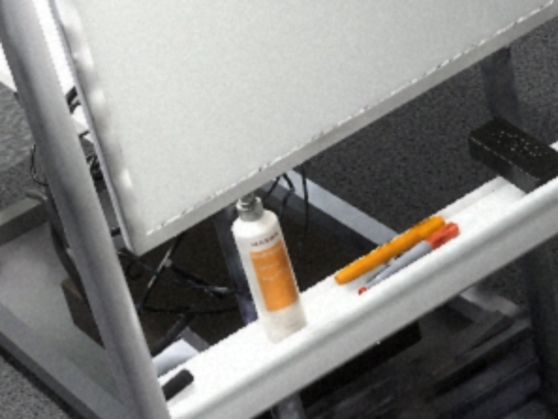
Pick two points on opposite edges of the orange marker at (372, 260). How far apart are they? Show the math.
Real span ≈ 10.7 cm
Endpoints: (336, 281), (418, 234)
Apparent span = √((418 - 336)² + (281 - 234)²) = 95 px
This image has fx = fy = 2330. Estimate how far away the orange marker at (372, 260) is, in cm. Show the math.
Distance from the camera = focal length · real span / apparent span = 2330 · 10.7 / 95 = 262.4 cm
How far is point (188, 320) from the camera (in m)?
3.093
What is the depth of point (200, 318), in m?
3.638
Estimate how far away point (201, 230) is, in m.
3.847
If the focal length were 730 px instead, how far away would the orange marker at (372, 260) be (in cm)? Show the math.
Distance from the camera = focal length · real span / apparent span = 730 · 10.7 / 95 = 82.2 cm
